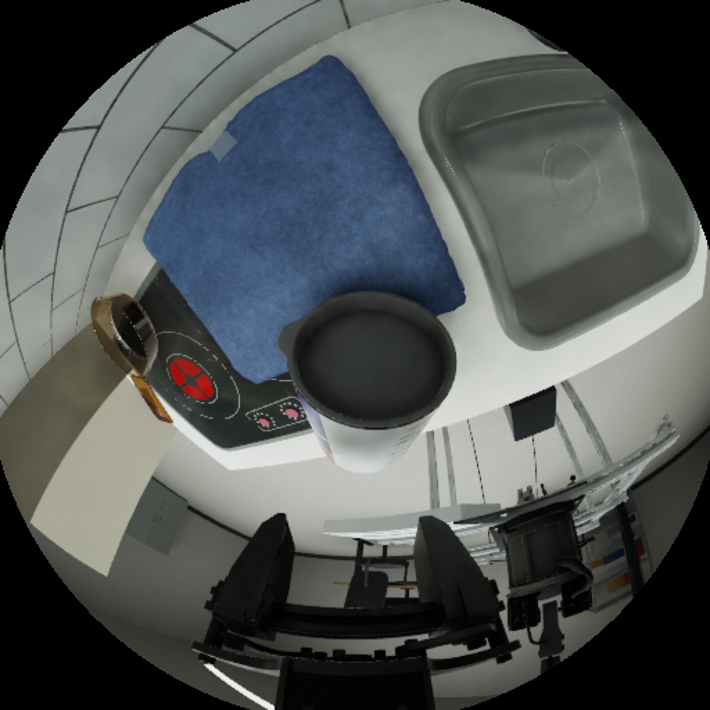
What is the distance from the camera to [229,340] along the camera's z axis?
0.150 metres

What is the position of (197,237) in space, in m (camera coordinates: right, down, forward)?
(-0.087, -0.065, 0.112)

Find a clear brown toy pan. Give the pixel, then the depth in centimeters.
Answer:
(133,340), 18.1 centimeters

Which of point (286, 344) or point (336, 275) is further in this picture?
point (336, 275)

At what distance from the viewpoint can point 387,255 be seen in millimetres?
111

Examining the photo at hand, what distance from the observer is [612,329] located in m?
0.126

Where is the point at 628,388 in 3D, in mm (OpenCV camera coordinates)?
(1755, 218, 940)

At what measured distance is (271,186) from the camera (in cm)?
9.6

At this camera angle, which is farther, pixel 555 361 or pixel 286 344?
pixel 555 361

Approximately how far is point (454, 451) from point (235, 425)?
1.431 m

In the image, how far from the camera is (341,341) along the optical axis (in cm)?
10.7

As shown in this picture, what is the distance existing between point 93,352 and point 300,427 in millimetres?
247

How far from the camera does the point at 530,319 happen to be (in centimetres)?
14.9

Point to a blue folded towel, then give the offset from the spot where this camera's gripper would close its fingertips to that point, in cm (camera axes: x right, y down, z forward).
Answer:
(309, 160), offset (-2.0, -16.2, -0.2)

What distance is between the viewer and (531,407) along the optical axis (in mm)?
625

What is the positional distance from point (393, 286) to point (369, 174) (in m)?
0.054

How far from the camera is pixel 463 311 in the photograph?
141 mm

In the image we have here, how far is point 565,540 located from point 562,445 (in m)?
1.746

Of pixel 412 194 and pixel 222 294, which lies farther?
pixel 222 294
